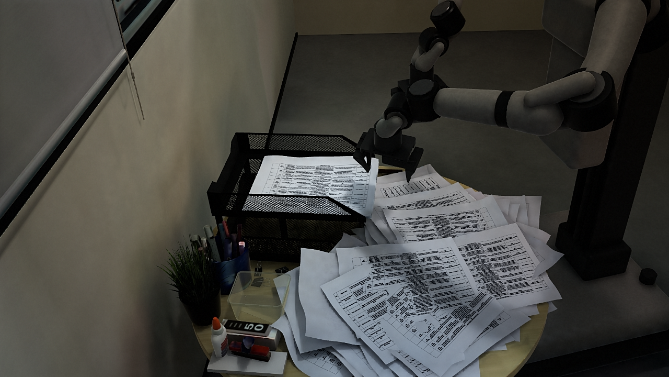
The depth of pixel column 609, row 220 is 160 cm.
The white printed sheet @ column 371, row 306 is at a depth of 128 cm.
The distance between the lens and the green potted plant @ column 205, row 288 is 124 cm.
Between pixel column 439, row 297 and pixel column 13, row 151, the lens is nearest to pixel column 13, row 151.
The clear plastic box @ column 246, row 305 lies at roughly 125 cm from the camera.
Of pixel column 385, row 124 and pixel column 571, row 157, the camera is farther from pixel column 571, row 157.
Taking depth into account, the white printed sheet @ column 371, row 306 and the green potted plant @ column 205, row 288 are 34 cm apart.
